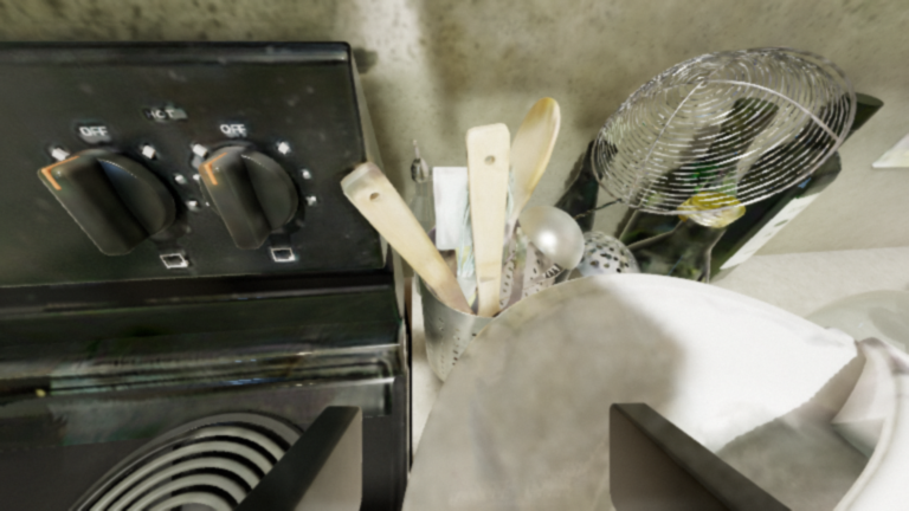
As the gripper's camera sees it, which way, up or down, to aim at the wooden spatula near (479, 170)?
Up.

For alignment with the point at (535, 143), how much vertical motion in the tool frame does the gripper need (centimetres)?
Up 12.9 centimetres.

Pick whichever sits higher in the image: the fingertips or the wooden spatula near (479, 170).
The wooden spatula near (479, 170).

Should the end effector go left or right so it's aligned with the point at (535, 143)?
Right.

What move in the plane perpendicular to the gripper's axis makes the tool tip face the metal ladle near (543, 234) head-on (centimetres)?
Right 5.4 centimetres, up 6.0 centimetres.

